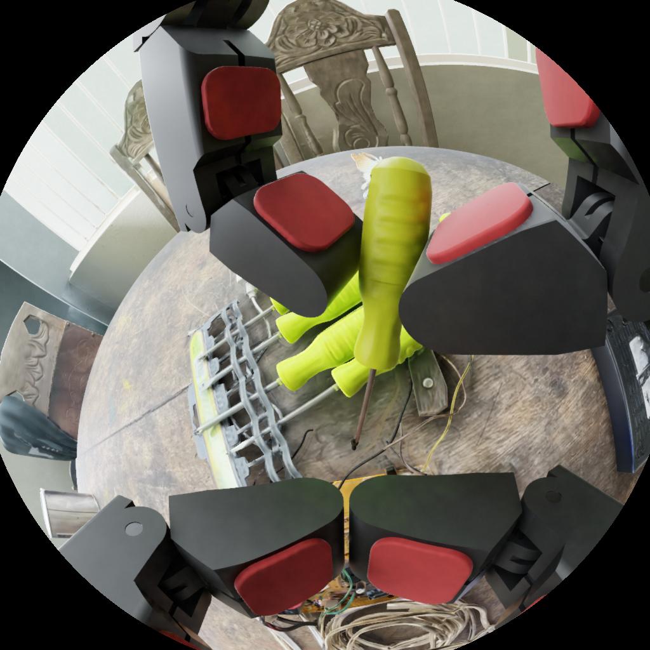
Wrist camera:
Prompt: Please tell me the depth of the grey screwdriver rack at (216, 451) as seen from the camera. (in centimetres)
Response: 16.9 centimetres

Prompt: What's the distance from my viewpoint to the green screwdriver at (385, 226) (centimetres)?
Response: 7.1 centimetres

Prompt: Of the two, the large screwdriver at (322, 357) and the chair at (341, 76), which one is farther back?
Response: the chair

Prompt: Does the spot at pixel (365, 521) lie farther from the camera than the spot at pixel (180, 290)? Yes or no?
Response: no

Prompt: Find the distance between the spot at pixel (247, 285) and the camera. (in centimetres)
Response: 24.5 centimetres

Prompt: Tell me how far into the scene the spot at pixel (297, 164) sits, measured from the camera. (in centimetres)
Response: 38.0 centimetres

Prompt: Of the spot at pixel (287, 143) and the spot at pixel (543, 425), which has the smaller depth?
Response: the spot at pixel (543, 425)

